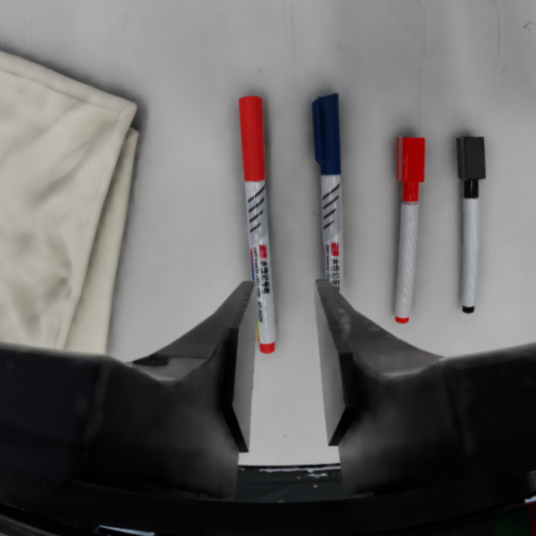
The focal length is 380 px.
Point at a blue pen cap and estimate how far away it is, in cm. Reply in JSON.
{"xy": [328, 137], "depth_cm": 18.4}
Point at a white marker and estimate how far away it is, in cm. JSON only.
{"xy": [474, 222], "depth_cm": 19.5}
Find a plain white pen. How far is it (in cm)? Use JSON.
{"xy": [407, 279], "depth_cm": 20.1}
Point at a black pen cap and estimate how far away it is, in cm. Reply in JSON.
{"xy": [470, 168], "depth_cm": 18.6}
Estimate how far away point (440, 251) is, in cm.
20.9
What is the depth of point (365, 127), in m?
0.20
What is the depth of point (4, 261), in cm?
18.4
